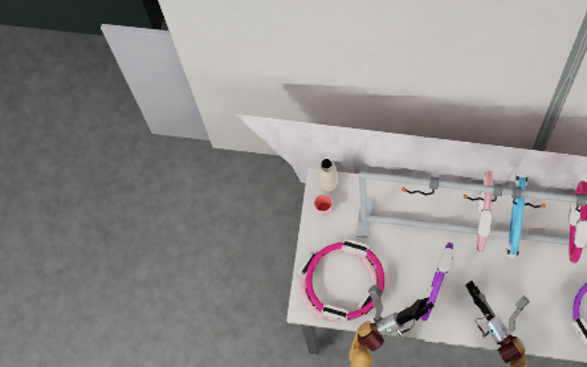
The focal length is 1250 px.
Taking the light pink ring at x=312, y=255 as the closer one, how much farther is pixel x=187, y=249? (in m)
0.84
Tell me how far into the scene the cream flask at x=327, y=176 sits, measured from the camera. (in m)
4.45
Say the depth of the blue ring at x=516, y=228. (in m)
4.13
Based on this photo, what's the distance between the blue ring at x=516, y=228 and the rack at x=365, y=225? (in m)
0.63
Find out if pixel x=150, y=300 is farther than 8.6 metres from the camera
no
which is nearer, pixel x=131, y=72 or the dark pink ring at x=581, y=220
dark pink ring at x=581, y=220
